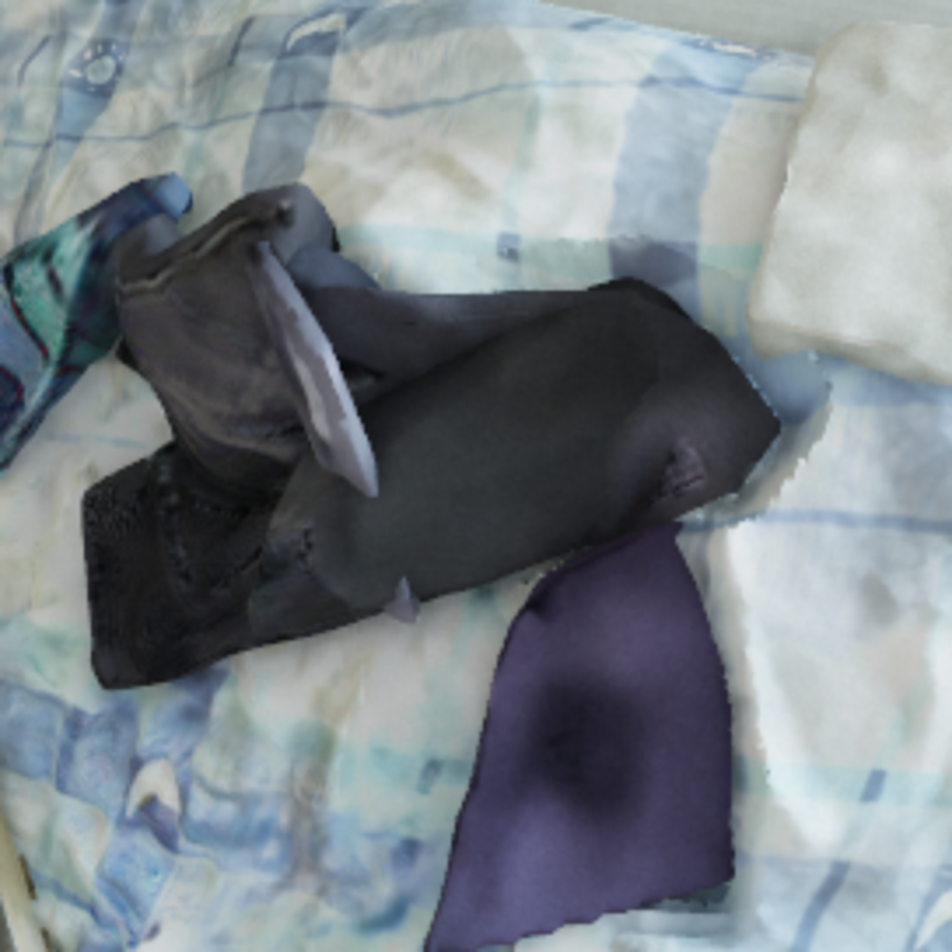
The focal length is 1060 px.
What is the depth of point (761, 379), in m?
0.63
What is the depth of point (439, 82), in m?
0.70
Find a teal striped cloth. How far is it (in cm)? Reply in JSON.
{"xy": [57, 334], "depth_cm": 77.2}
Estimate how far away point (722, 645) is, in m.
0.61
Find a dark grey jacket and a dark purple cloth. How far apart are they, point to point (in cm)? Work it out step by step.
Dark grey jacket: pixel (285, 313), depth ≈ 60.2 cm
Dark purple cloth: pixel (621, 624), depth ≈ 63.1 cm
Gap across the image ≈ 27.0 cm
Depth gap = 63.1 - 60.2 = 2.9 cm
Distance = √(gap across the image² + depth gap²) = √(27.0² + 2.9²) = 27.2 cm
